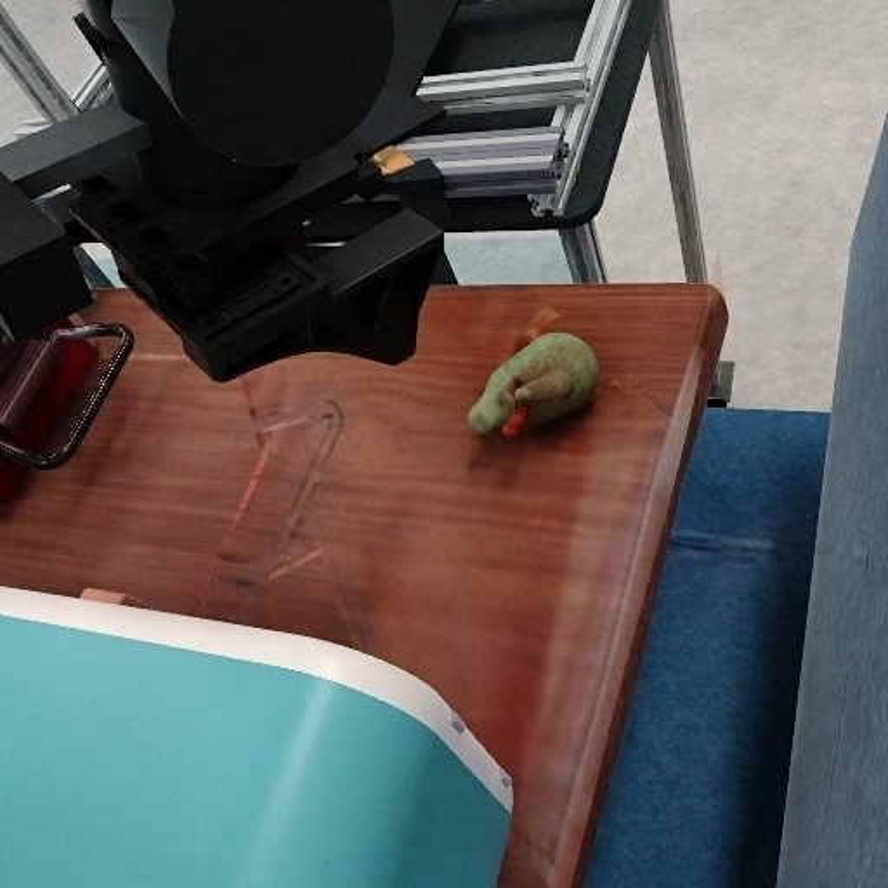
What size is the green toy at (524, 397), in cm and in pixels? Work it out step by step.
True size ≈ 6.8 cm
Endpoints: (478, 433), (591, 348)
Apparent size = √((591 − 478)² + (433 − 348)²) = 141 px
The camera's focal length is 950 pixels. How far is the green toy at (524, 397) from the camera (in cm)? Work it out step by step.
Distance from the camera = focal length × true size ÷ apparent size = 950 × 6.8 ÷ 141 = 45.8 cm
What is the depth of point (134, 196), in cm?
32.6
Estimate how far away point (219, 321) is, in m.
0.31
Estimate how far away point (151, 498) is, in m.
0.53
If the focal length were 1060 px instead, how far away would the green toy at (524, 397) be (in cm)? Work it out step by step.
Distance from the camera = focal length × true size ÷ apparent size = 1060 × 6.8 ÷ 141 = 51.1 cm
